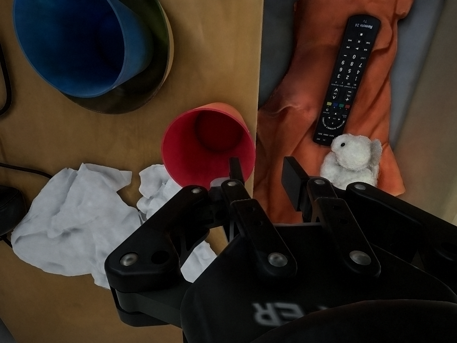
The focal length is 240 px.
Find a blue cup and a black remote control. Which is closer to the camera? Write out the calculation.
Blue cup: pixel (54, 42), depth ~ 19.0 cm
Black remote control: pixel (358, 44), depth ~ 38.5 cm
Comparison: 19.0 < 38.5
Answer: blue cup
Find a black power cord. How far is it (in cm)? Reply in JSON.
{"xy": [6, 108], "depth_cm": 27.0}
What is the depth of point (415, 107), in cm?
43.5
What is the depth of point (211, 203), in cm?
11.8
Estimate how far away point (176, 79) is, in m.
0.25
